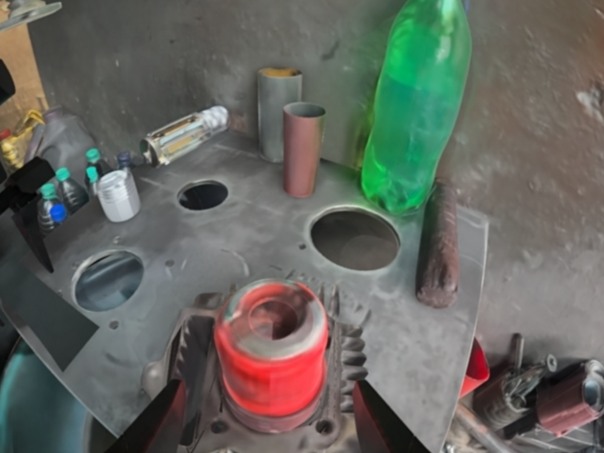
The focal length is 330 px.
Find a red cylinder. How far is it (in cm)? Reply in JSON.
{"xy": [288, 370], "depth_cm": 9.2}
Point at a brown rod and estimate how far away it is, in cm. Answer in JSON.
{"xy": [440, 287], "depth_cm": 24.6}
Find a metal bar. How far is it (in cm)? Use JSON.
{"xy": [463, 420], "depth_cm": 48.1}
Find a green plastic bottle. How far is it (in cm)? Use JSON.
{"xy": [434, 11], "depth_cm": 19.4}
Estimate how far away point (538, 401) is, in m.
0.418
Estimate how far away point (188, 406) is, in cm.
18.2
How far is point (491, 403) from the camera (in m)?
0.451
